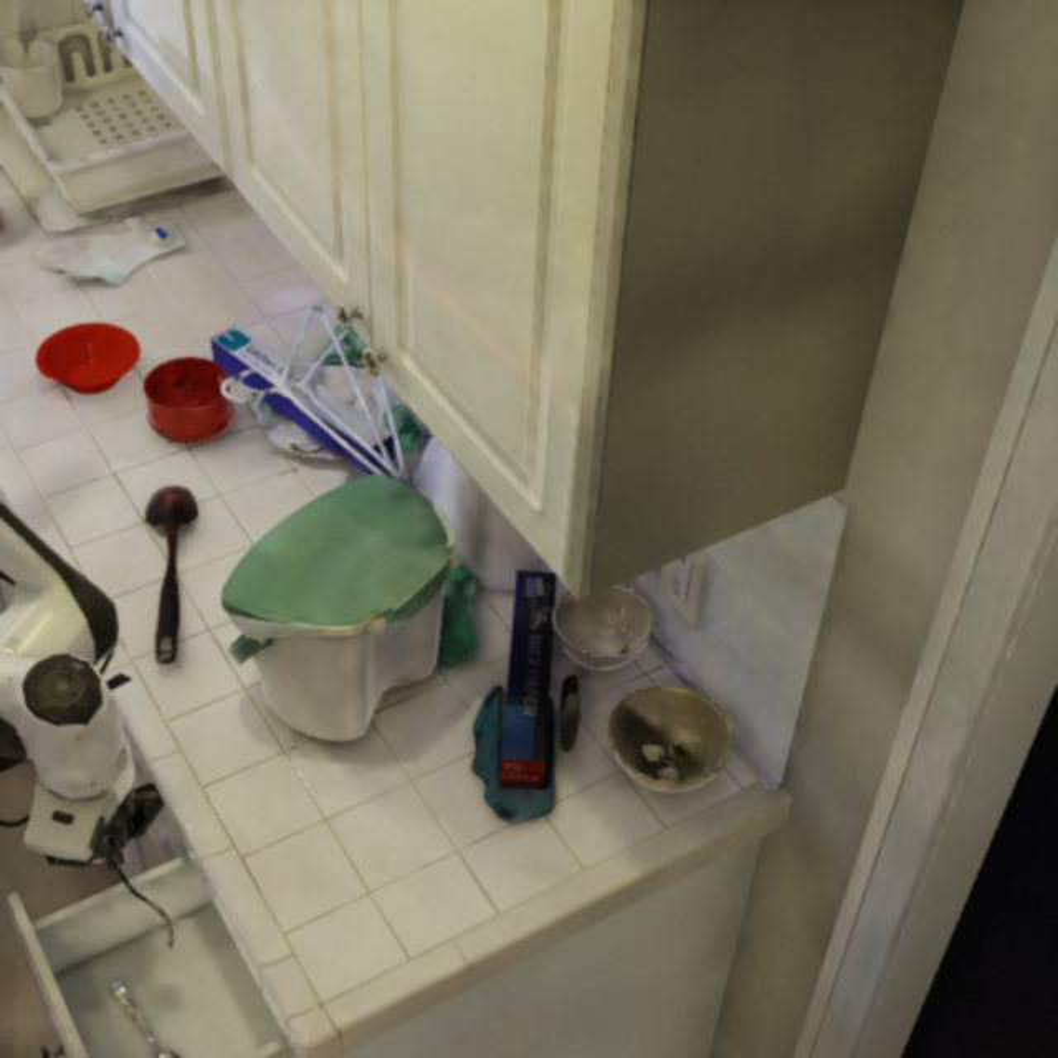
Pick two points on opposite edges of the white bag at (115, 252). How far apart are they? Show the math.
Physical span ≈ 20.6 cm
Edges: (59, 269), (179, 233)
Span in pixels = √((179 − 59)² + (269 − 233)²) = 125 px
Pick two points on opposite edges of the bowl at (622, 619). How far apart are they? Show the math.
Physical span ≈ 12.7 cm
Edges: (555, 634), (654, 621)
Span in pixels = √((654 − 555)² + (634 − 621)²) = 100 px
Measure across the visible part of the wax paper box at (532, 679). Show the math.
Physical span ≈ 5.1 cm
Edges: (507, 678), (550, 681)
Span in pixels = √((550 − 507)² + (681 − 678)²) = 43 px
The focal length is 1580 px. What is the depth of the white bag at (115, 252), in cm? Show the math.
Distance from the camera = focal length × physical span ÷ span in pixels = 1580 × 20.6 ÷ 125 = 260.4 cm
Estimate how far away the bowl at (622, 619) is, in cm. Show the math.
Distance from the camera = focal length × physical span ÷ span in pixels = 1580 × 12.7 ÷ 100 = 200.7 cm
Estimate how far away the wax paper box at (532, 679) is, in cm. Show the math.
Distance from the camera = focal length × physical span ÷ span in pixels = 1580 × 5.1 ÷ 43 = 187.4 cm
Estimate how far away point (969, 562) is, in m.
1.389
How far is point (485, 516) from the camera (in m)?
1.998
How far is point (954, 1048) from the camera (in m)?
2.635
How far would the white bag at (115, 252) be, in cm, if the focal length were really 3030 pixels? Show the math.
Distance from the camera = focal length × physical span ÷ span in pixels = 3030 × 20.6 ÷ 125 = 499.3 cm
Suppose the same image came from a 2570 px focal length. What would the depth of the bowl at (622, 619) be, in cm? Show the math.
Distance from the camera = focal length × physical span ÷ span in pixels = 2570 × 12.7 ÷ 100 = 326.4 cm
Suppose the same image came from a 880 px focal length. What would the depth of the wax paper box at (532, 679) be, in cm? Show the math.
Distance from the camera = focal length × physical span ÷ span in pixels = 880 × 5.1 ÷ 43 = 104.4 cm
